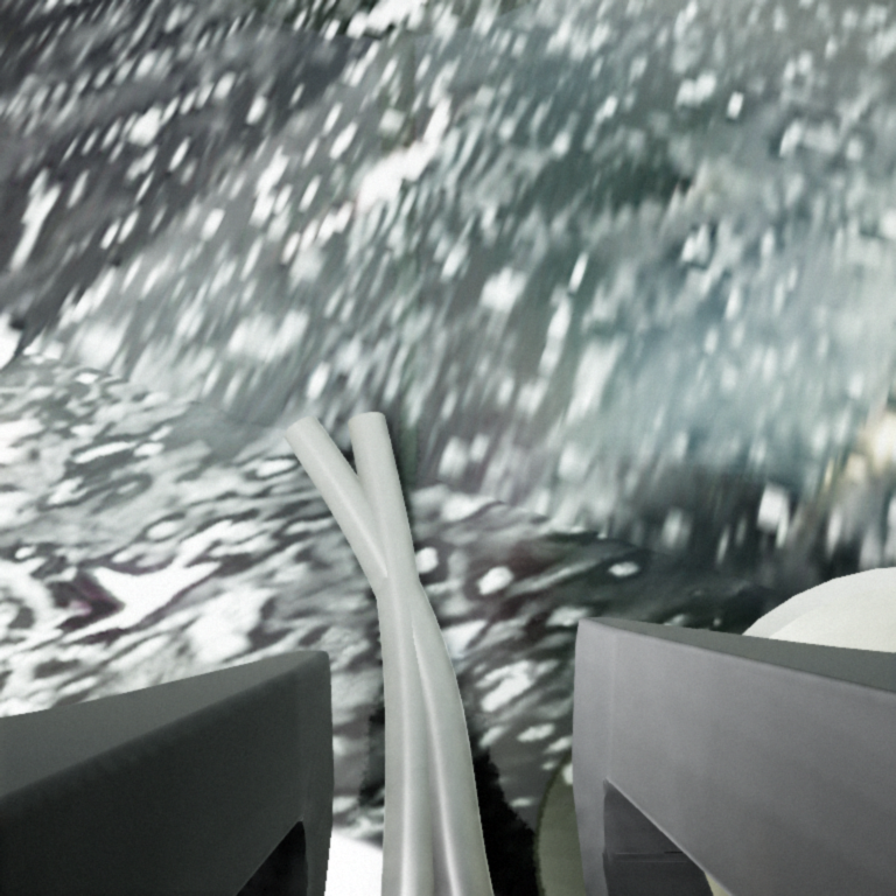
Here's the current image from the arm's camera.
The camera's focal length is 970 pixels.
In the image from the wrist camera, what shift lines the gripper up on point x=225, y=322 (mm)? Format: JSON Use signs: + is right and down. -> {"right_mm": -40, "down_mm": -20}
left/right + up/down from the gripper axis to point x=515, y=183
Report lengths in mm. Format: JSON Positive means right and down. -> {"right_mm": 12, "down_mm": -45}
distance from camera to the crossed grey rods (mm)? Format: JSON -> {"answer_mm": 145}
